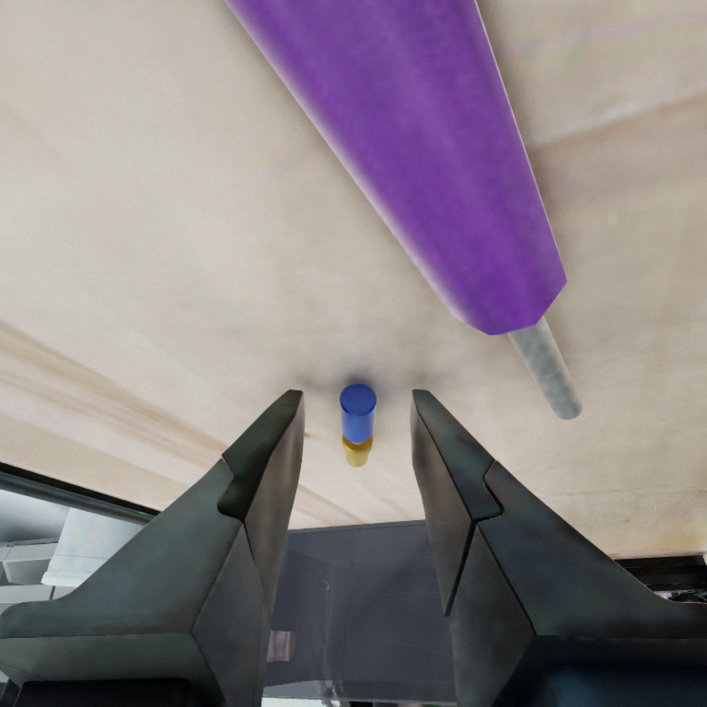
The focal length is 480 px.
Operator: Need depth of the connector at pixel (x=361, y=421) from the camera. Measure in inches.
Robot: Somewhere near 5.0 in.
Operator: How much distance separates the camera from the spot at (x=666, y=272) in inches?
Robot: The camera is 3.6 in from the spot at (x=666, y=272).
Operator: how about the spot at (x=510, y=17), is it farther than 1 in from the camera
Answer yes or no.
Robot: Yes
